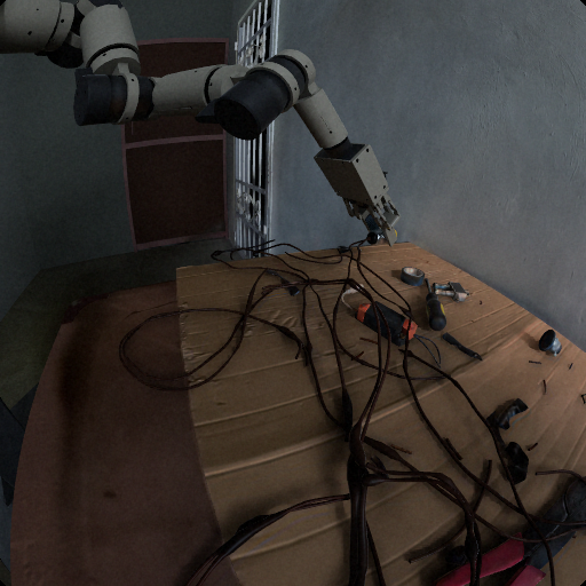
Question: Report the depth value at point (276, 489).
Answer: 16.4 centimeters

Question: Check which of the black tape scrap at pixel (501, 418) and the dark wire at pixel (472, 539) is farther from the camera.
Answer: The black tape scrap

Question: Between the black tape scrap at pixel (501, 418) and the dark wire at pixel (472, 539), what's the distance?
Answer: 15.6 centimeters

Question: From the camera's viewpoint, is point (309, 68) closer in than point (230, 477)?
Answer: Nope

